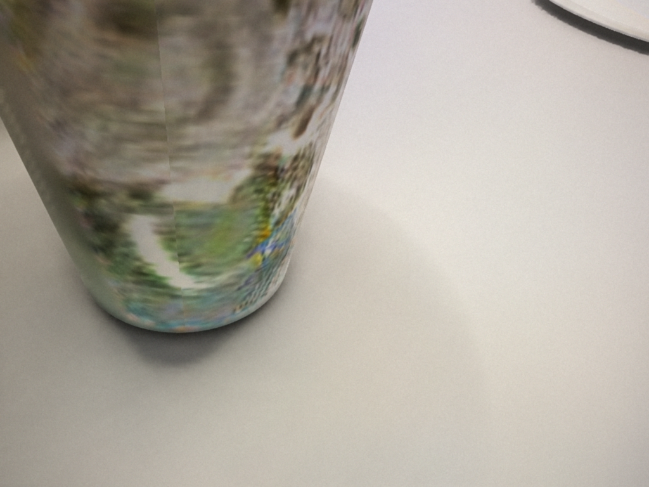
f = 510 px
Give the 3D distance separating the spot at pixel [207, 304] and the spot at pixel [217, 354].
Straight line: 1.5 centimeters.
What is the distance between the spot at pixel [97, 256] and the spot at pixel [522, 244], measured point to point?
Estimated: 13.8 centimeters.
Does the camera see the spot at pixel [217, 354] from a shorter distance than the spot at pixel [585, 30]?
yes
Please identify which of the spot at pixel [97, 256] and the spot at pixel [30, 127] is nearest the camera.
The spot at pixel [30, 127] is the nearer one.
what is distance of the spot at pixel [207, 304] to the camera
Looks like 12.6 centimeters.
How far does the camera sit from the spot at pixel [522, 244]?
About 18.1 centimeters from the camera.
